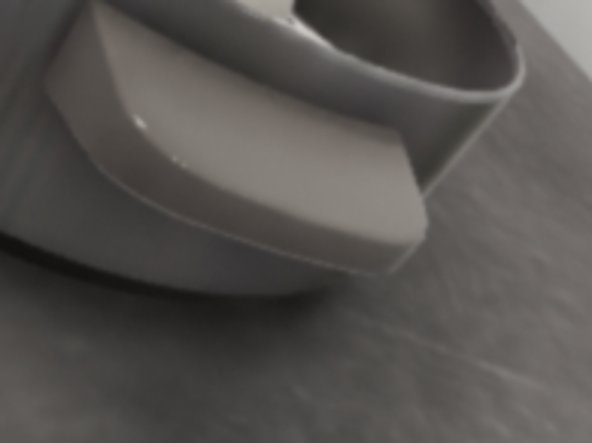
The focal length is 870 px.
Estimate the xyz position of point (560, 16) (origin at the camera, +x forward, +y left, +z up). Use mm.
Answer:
(824, -256, 199)

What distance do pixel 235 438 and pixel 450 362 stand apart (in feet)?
0.330

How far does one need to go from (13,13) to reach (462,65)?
0.189m

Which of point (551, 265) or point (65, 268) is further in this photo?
point (551, 265)

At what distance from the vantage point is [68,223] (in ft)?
0.638

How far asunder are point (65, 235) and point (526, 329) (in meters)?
0.198

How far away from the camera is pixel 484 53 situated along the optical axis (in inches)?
12.08

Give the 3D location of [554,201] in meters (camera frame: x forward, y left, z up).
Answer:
(0.462, -0.138, 0.011)

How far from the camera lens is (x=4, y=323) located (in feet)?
0.631

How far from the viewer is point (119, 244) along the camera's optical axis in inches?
7.88

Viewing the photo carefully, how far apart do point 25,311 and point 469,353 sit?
15.4cm

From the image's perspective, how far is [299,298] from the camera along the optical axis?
0.261 metres

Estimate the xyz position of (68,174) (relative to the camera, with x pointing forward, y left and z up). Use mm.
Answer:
(187, 48, 10)

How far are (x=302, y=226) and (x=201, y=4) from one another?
1.89 inches

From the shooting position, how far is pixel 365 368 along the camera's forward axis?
25.5 centimetres

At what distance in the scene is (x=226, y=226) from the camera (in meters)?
0.149

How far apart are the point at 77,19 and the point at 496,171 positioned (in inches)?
12.35

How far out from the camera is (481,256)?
0.357 m

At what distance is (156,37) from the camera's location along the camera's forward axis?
0.167 m
